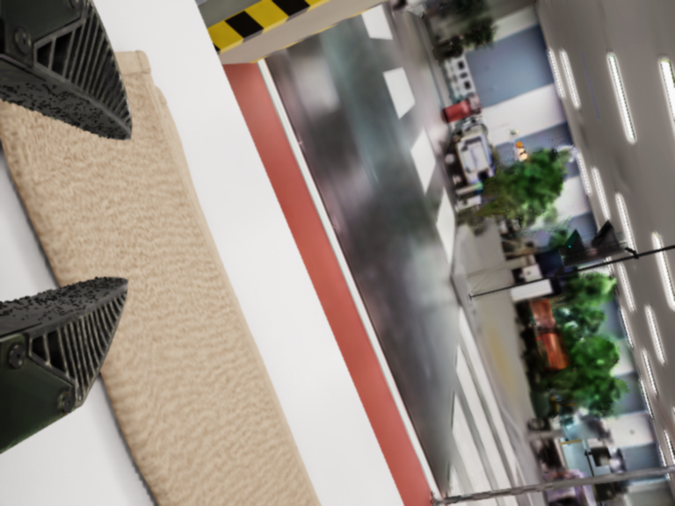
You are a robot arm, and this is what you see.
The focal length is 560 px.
How far does the camera sit from point 238,235? Measure in cm.
Answer: About 50.8 cm.
Which of these is closer to the viewer: point 126,86 or point 302,474?
Answer: Point 126,86 is nearer.
Next, the distance between point 238,354 and point 126,86. Measure in cm.
Answer: Best guess: 21.0 cm.
